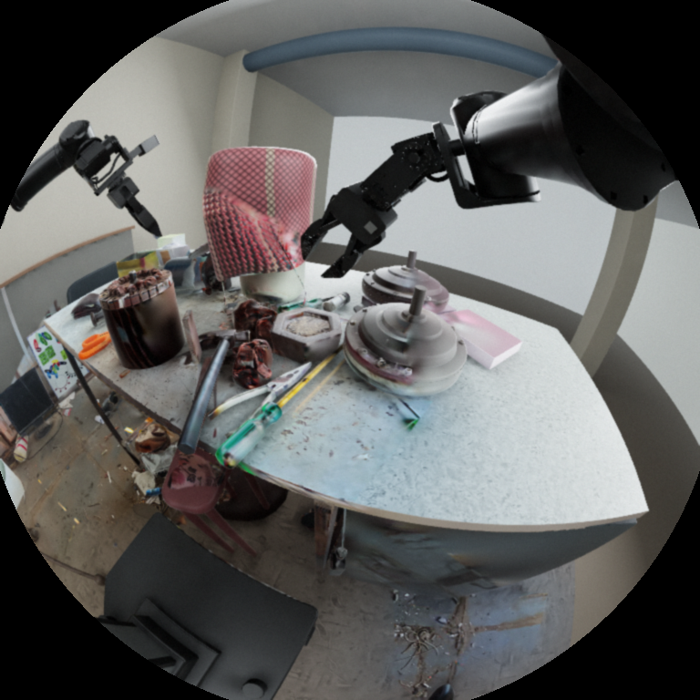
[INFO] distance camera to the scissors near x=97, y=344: 0.333m
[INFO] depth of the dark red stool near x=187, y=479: 0.434m
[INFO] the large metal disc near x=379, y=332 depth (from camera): 0.346m
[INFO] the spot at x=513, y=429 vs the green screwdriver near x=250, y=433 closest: the green screwdriver near x=250, y=433
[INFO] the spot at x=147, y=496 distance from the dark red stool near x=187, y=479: 0.732m
